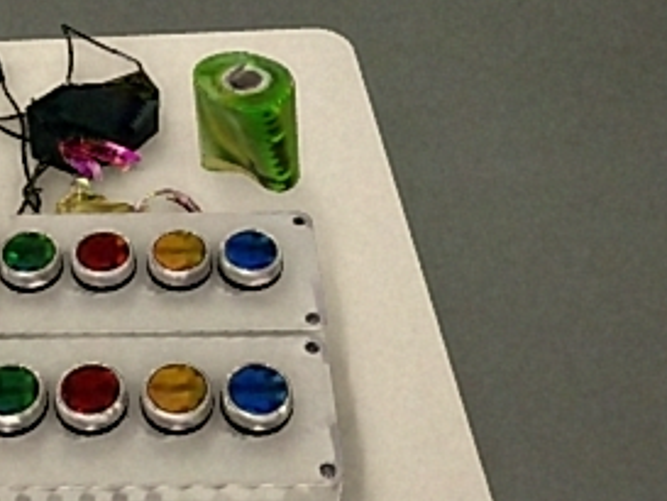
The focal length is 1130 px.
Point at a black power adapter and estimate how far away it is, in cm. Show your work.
Location: (120, 123)
Endpoints: (49, 91), (152, 136)
Apparent size = sqrt((152 - 49)**2 + (136 - 91)**2) = 112 px
True size ~ 6.8 cm
Depth = focal length * true size / apparent size = 1130 * 6.8 / 112 = 68.6 cm
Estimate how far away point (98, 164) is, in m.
0.651
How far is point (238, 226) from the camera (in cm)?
53.2
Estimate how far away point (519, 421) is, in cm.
142.4
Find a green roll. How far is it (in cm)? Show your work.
Location: (255, 89)
Endpoints: (242, 51), (249, 175)
Apparent size = sqrt((249 - 242)**2 + (175 - 51)**2) = 124 px
True size ~ 7.2 cm
Depth = focal length * true size / apparent size = 1130 * 7.2 / 124 = 65.6 cm
